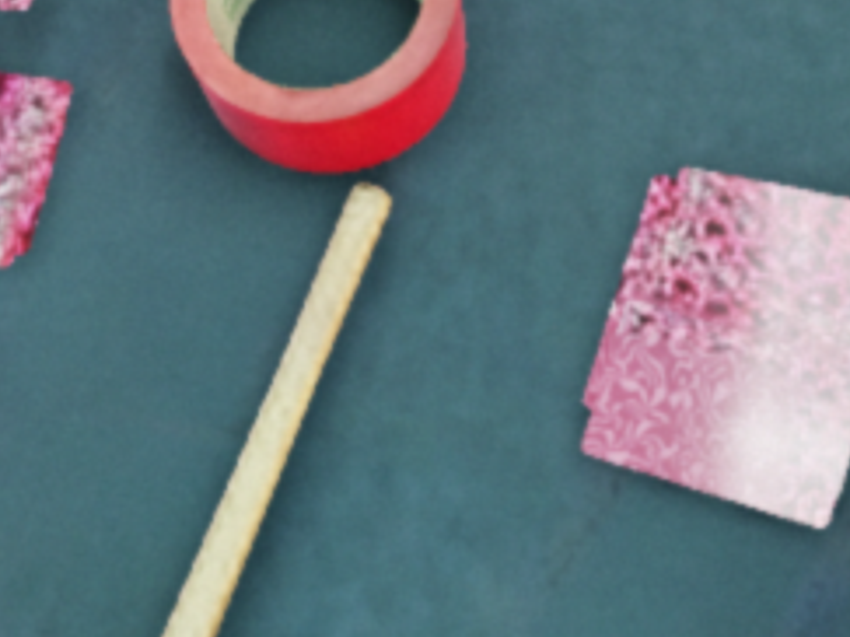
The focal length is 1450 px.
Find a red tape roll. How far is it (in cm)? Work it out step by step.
Pixel: (404, 96)
Opposite edges: (171, 17), (461, 17)
Apparent size = 461 - 171 = 290 px
True size: about 10.0 cm
Distance = focal length * true size / apparent size = 1450 * 10.0 / 290 = 50.0 cm
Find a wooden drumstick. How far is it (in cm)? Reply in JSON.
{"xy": [313, 323], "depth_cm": 49.6}
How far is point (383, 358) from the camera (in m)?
0.508
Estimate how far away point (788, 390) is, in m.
0.496
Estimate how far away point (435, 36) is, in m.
0.493
